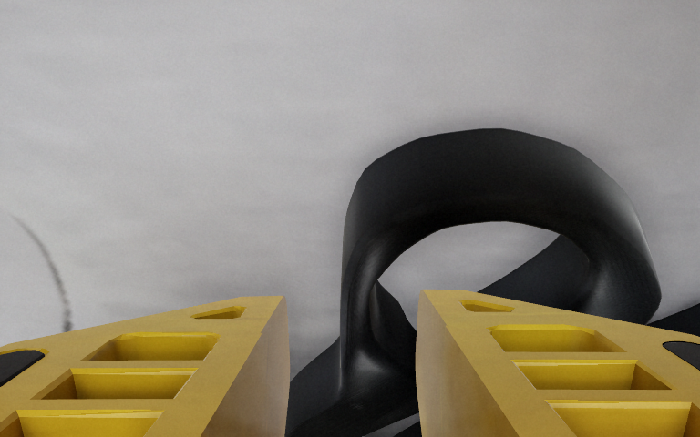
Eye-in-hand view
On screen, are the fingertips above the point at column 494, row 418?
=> Yes.
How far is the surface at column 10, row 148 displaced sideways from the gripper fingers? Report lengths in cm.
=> Left: 4.3 centimetres.
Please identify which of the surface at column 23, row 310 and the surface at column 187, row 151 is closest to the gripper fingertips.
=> The surface at column 187, row 151.
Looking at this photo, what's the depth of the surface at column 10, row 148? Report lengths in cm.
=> Approximately 10.4 centimetres.
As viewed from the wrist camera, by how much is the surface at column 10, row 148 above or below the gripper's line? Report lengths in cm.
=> Up: 2.5 centimetres.
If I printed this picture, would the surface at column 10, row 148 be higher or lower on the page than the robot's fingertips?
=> Higher.
